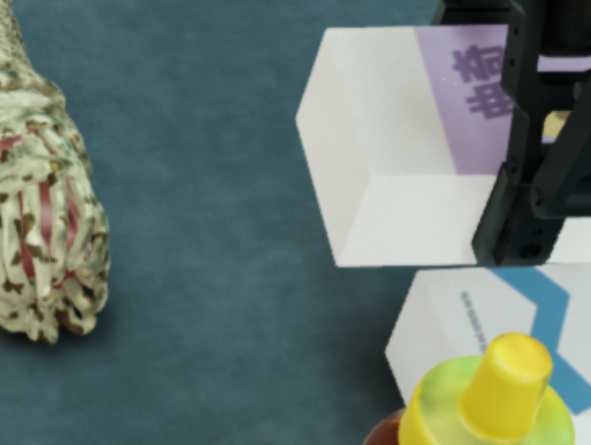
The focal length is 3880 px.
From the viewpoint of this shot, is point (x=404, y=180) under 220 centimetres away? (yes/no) Yes
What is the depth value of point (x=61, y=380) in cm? 114.7
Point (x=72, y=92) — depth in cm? 123.0
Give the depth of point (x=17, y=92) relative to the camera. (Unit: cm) 116.1
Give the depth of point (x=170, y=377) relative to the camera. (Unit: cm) 115.8
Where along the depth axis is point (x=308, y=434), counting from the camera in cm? 115.6
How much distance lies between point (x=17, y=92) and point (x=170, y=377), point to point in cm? 9.7
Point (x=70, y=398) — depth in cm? 114.3
